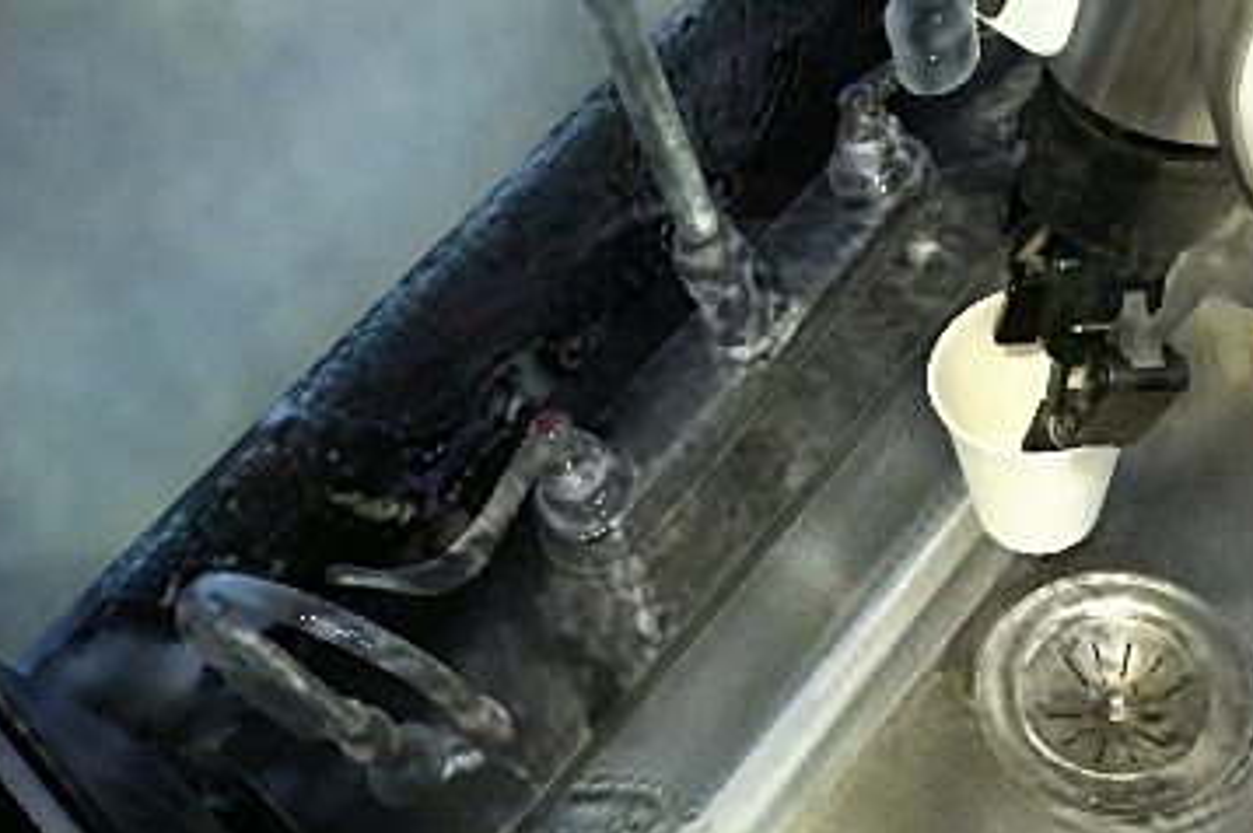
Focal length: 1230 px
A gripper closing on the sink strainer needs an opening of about 8.4cm.
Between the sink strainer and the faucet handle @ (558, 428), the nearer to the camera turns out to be the faucet handle.
